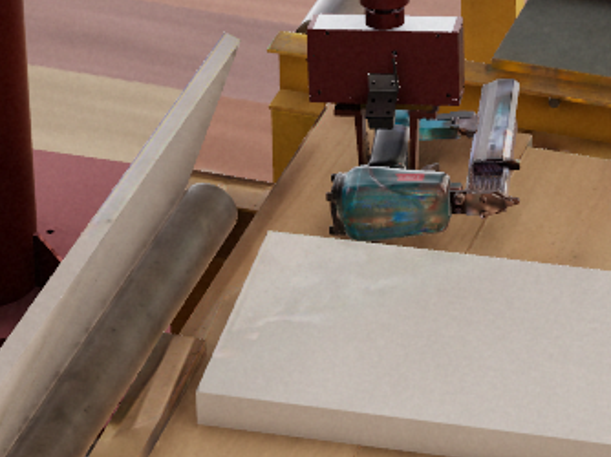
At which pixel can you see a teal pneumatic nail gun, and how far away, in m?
(372, 211), 3.783 m

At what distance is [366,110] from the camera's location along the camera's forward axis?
3.814 meters

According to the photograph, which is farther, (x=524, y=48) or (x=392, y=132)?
(x=524, y=48)

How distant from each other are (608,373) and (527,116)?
66.2cm

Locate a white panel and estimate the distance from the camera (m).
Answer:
(368, 373), 3.593 m

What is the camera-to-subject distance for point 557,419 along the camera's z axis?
3.532 metres

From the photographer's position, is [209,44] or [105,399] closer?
[105,399]

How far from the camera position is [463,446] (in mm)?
3539

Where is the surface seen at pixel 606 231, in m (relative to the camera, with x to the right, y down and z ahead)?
(0.280, 0.003, 3.841)

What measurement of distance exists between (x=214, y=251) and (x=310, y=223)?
114mm

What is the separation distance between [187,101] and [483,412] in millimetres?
443

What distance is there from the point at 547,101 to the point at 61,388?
2.415 feet

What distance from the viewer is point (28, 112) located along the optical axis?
14.321 feet

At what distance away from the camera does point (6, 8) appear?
426.2 centimetres

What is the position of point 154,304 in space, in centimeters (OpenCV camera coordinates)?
(-14.0, 7.0, 380.5)

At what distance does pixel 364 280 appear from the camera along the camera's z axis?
3.714 metres

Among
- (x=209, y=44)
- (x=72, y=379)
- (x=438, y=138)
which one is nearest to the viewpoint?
(x=72, y=379)

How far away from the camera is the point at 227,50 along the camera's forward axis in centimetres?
385.0

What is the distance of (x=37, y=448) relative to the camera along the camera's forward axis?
3605mm
